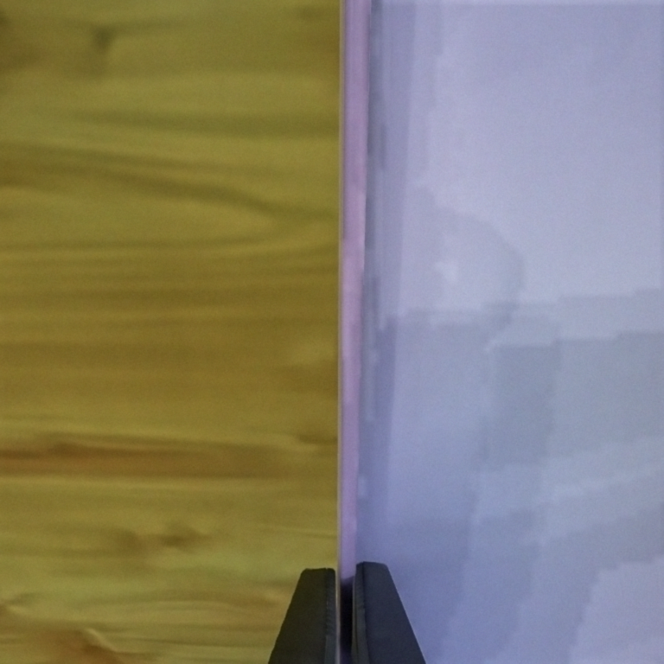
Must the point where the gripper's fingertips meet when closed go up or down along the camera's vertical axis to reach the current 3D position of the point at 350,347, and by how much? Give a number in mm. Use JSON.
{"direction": "up", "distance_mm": 37}

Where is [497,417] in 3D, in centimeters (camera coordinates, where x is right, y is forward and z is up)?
(2.6, 10.4, -1.3)

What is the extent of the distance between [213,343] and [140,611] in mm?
169

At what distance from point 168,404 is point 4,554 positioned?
0.427ft

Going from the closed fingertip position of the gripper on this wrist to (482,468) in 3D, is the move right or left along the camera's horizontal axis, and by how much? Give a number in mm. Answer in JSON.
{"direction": "right", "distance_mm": 23}

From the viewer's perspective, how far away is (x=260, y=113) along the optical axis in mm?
218

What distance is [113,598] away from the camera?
13.33 inches

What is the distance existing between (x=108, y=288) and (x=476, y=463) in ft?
0.603

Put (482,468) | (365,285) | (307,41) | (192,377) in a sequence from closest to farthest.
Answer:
(365,285) → (482,468) → (307,41) → (192,377)

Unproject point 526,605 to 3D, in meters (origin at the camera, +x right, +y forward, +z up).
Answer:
(0.039, 0.135, -0.055)

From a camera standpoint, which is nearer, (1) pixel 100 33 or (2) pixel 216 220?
(1) pixel 100 33

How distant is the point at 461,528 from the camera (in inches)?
4.54

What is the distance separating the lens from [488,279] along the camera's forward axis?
0.090 m

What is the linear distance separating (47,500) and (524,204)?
28.6 cm

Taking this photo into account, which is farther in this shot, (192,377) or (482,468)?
(192,377)

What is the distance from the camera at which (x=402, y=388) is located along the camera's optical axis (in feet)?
0.310

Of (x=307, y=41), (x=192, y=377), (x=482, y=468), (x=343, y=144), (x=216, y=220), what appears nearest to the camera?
(x=343, y=144)

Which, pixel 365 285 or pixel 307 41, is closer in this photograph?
pixel 365 285

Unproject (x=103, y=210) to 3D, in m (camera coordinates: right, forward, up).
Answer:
(-0.081, 0.237, 0.043)

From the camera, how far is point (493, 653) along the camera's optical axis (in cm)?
14.0

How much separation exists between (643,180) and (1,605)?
14.53 inches

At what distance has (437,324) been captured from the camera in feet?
0.298

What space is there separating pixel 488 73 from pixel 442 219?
0.017m

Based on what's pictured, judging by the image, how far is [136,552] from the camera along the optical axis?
1.054 feet

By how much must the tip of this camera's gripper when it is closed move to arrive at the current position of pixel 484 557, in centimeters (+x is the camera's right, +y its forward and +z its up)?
(2.6, 2.2, -0.3)

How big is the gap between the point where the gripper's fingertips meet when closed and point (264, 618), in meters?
0.268

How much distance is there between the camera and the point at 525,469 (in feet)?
0.370
